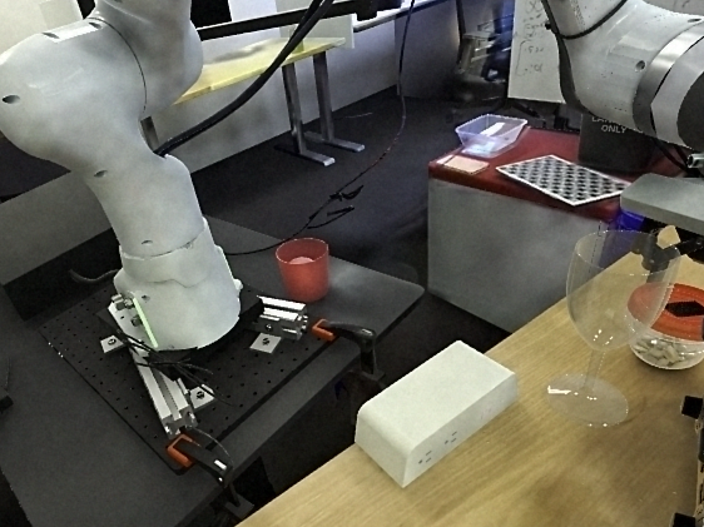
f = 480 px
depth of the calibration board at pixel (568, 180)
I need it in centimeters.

approximately 144.0 centimetres

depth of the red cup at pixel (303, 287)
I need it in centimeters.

approximately 76.1 centimetres

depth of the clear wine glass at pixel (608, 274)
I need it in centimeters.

approximately 50.0 centimetres

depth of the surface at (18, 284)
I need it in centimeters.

approximately 77.2 centimetres

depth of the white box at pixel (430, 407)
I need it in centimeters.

approximately 55.9 centimetres

